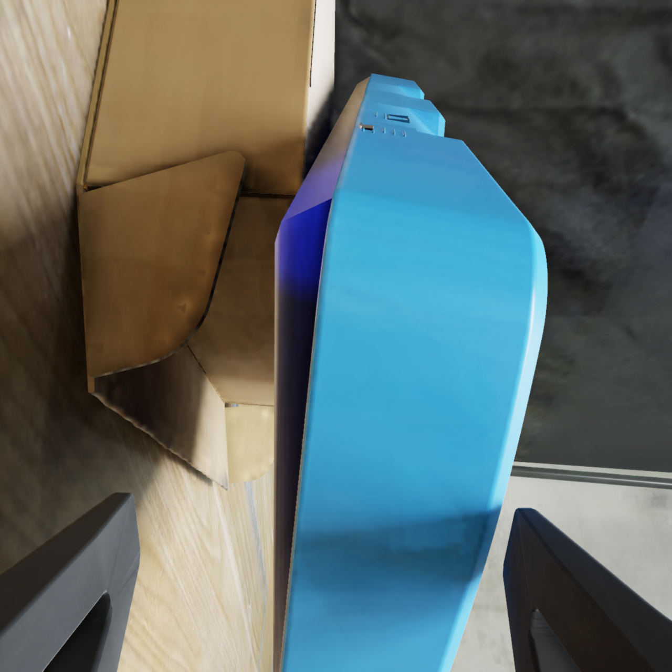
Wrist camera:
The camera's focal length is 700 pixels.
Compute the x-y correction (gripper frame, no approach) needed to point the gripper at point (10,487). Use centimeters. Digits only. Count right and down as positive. (-7, 3)
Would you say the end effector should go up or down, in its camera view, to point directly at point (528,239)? up
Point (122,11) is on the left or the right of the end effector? left
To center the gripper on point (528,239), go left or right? right
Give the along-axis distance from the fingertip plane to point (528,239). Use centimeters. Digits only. 1
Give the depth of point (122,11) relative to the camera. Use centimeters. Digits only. 20
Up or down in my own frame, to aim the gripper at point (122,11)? up
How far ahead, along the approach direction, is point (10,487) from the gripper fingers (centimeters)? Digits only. 4
